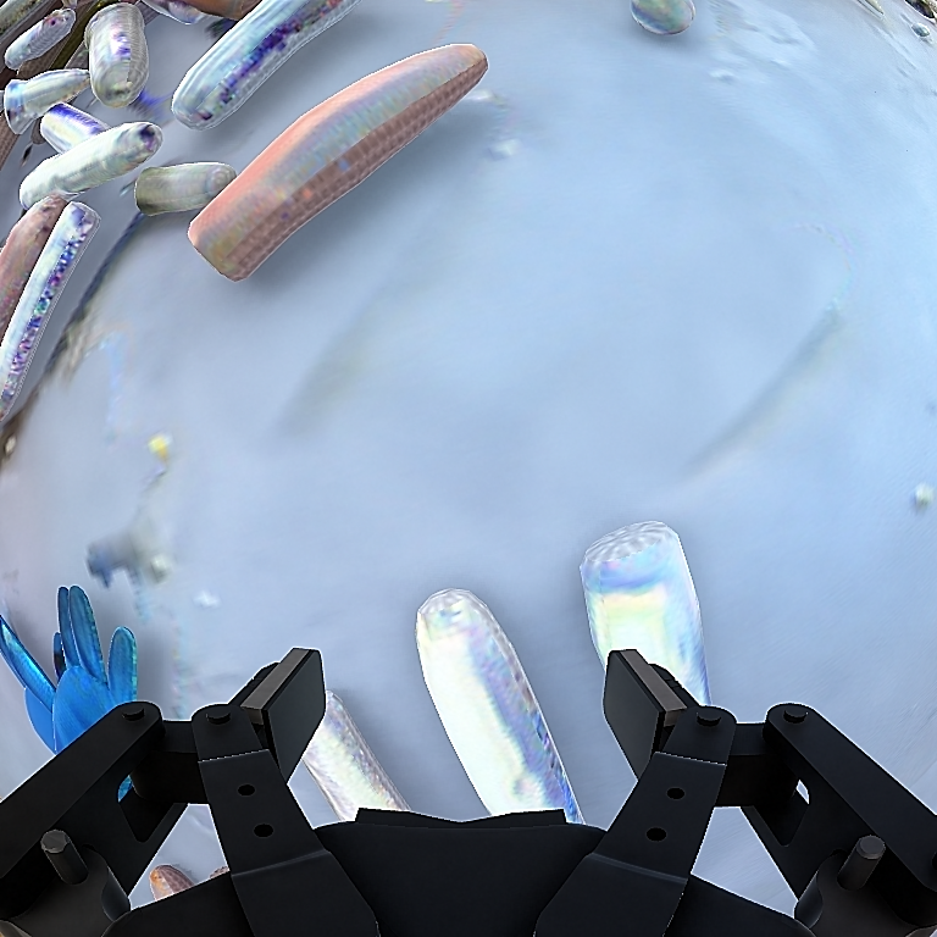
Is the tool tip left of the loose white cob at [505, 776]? yes
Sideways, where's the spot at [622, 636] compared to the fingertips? Just about 2.5 inches to the right.
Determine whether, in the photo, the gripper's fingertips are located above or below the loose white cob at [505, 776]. The gripper's fingertips appear above the loose white cob at [505, 776] in the photo.
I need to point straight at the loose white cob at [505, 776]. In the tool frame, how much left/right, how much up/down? To center the loose white cob at [505, 776] on the tool axis, the gripper moves 0.7 inches to the right and 3.2 inches down.
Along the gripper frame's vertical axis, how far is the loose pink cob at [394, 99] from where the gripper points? It's 8.9 inches up.
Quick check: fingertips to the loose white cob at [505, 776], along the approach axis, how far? 2.0 inches ahead.
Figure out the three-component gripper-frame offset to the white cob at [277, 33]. It's 4.4 inches to the left, 12.3 inches up and 2.0 inches forward.
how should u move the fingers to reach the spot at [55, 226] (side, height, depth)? Approximately 9.9 inches to the left, 8.1 inches up and 2.2 inches forward.
